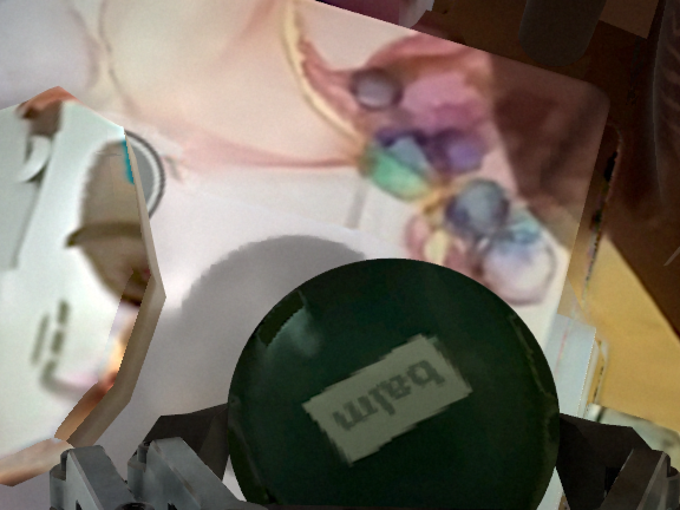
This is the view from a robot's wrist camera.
Compute the depth of the spot at pixel column 381, row 333 in camera coordinates. In cm, please.
21.9cm
Next: the spot at pixel column 485, row 445 or the spot at pixel column 437, row 237, which is closer to the camera?
The spot at pixel column 485, row 445
Please report the distance between the lens and the spot at pixel column 161, row 341. In cm, please.
29.8cm
Which one is farther, camera-wise: the spot at pixel column 354, row 56 or the spot at pixel column 327, row 376?
The spot at pixel column 354, row 56
Depth to the spot at pixel column 0, row 265, please. In cm, please.
26.1cm
How far would I have to move to get from the spot at pixel column 327, row 376 to the spot at pixel column 0, row 265 in a straight line? In cm, please.
11.0cm
How far apart, point to point, are the spot at pixel column 161, row 341 and the spot at pixel column 381, row 333? In cm, please.
10.7cm
If you measured straight from the spot at pixel column 354, row 56 to the spot at pixel column 485, row 445 with a ruler, what would you get? In cm, please.
18.5cm
